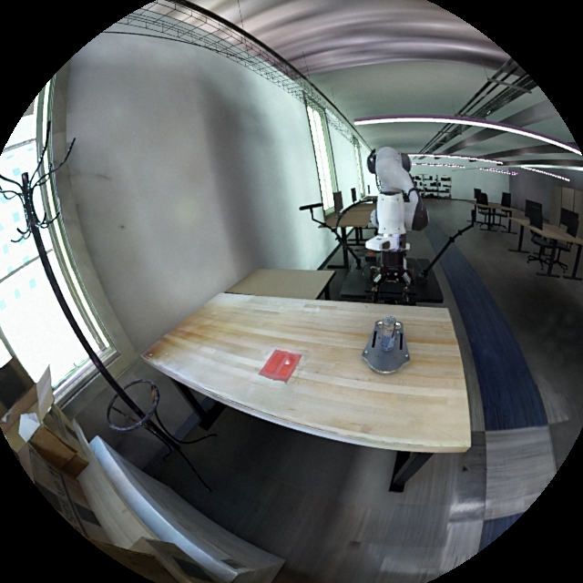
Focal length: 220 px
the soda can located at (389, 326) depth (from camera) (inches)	27.7
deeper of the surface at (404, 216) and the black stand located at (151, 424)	black stand located at (151, 424)
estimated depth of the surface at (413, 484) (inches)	29.4
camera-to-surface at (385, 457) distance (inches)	37.5
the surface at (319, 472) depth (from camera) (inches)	37.9
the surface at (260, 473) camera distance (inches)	39.2
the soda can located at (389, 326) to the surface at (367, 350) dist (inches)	5.8
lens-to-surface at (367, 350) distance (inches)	31.4
